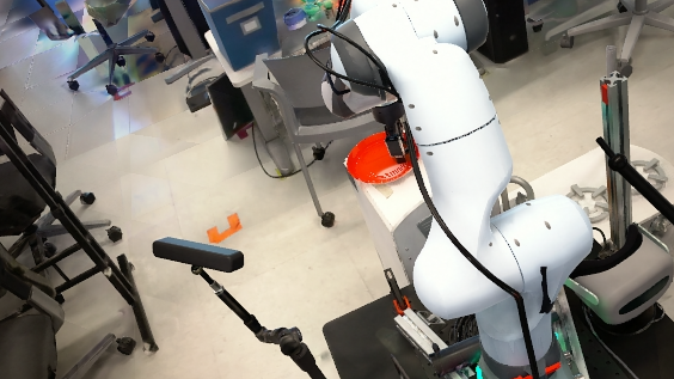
The red plate at (366, 165) and pixel (470, 321): which is further from the camera?
The red plate at (366, 165)
Pixel (509, 107) and pixel (337, 303): which is further from the camera?
Pixel (509, 107)
Pixel (279, 263) and pixel (461, 165): which is further from the camera?
Pixel (279, 263)
Pixel (650, 42) and pixel (151, 350): which is further from the camera?
Pixel (650, 42)
Roughly how far is pixel (470, 321) from the red plate at (366, 165) in the actual scene? A rough figure will do.
0.5m
How far apart, point to point, are pixel (461, 165) and pixel (151, 350)? A rough figure will do.
1.9m
